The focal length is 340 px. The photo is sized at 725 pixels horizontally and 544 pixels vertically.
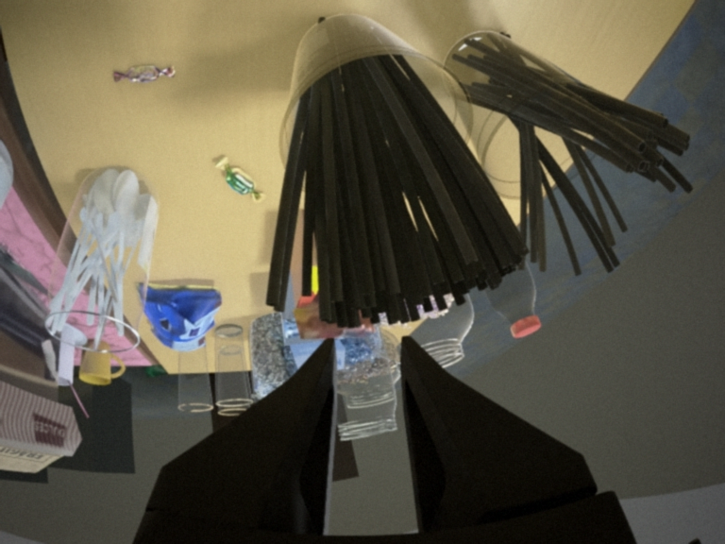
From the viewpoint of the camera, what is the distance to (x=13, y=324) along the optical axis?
0.273 metres

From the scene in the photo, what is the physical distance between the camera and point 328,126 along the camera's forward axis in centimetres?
19.3

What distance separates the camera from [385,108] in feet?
0.657

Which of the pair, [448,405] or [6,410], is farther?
[6,410]

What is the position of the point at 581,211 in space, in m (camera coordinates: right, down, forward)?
(0.173, -0.048, 0.230)

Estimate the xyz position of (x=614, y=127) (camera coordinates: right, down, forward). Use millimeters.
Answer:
(114, -65, 116)

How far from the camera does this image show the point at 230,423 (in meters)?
0.056

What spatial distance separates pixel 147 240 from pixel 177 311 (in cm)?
20.3

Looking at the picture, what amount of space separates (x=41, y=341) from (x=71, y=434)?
0.134 meters

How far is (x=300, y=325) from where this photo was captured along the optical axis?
1.379 feet

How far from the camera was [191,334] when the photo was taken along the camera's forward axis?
0.459 m

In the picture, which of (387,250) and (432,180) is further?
(387,250)

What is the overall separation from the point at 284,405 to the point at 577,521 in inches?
2.20

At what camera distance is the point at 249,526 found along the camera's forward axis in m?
0.033

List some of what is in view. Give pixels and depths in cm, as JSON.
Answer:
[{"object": "drinking glass", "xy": [197, 401], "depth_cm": 53.8}]

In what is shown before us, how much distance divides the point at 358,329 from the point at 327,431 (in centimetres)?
34.8

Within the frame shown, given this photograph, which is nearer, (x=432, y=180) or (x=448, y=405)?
(x=448, y=405)

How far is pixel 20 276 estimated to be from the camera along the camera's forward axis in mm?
326
